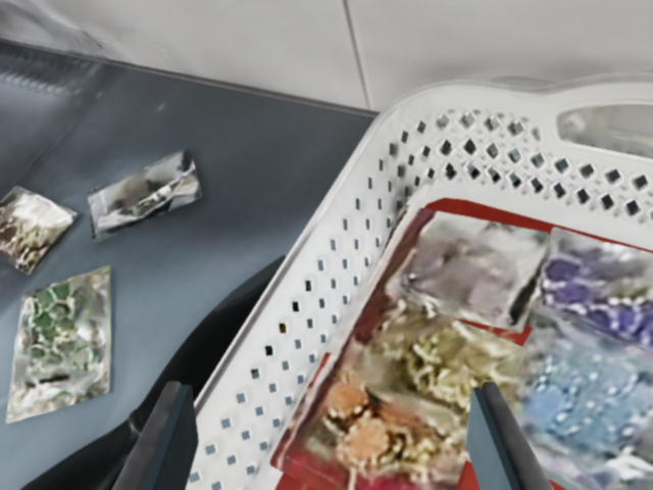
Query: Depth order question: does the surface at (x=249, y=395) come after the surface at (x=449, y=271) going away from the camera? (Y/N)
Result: N
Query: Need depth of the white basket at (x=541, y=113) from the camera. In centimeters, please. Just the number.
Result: 25.8
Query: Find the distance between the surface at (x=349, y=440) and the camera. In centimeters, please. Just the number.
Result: 24.3
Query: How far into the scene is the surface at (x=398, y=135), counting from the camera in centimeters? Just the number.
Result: 28.2
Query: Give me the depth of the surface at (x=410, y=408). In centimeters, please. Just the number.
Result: 24.3
